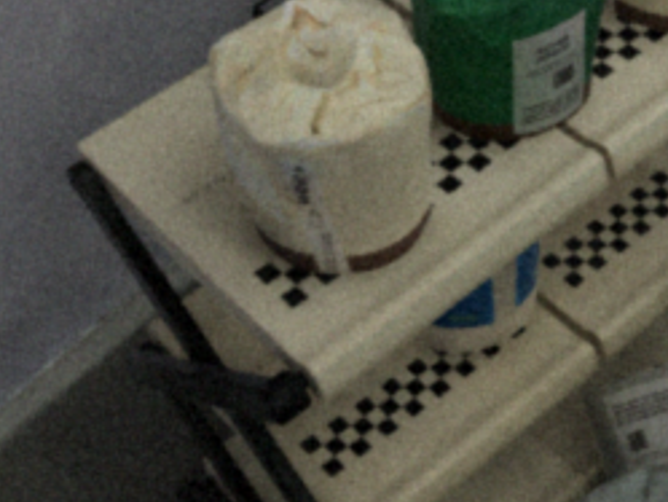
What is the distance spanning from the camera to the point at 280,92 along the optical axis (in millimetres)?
729

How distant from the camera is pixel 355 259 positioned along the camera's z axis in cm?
78.7

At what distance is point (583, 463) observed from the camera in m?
1.162

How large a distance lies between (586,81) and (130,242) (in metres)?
0.305

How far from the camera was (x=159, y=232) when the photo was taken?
2.743 feet

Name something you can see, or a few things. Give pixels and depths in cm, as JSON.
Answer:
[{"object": "green paper roll", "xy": [511, 25], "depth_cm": 77.3}, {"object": "cream paper roll", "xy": [350, 130], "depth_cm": 71.6}]

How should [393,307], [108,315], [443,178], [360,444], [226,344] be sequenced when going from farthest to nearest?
[108,315] > [226,344] > [360,444] > [443,178] > [393,307]

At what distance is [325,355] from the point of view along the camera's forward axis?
2.488ft

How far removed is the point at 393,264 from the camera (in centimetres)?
80.0

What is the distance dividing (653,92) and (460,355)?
9.94 inches

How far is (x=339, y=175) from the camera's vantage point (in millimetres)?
734

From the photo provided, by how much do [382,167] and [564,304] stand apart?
1.068 feet

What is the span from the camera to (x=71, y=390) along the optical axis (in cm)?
130.1

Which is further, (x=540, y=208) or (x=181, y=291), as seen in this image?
(x=181, y=291)

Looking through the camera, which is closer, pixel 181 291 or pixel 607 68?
pixel 607 68

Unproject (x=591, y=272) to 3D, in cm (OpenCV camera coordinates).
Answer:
(19.6, 1.6, 103.4)

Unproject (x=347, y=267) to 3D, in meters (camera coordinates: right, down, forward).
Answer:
(0.008, 0.009, 0.792)

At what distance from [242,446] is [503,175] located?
471 mm
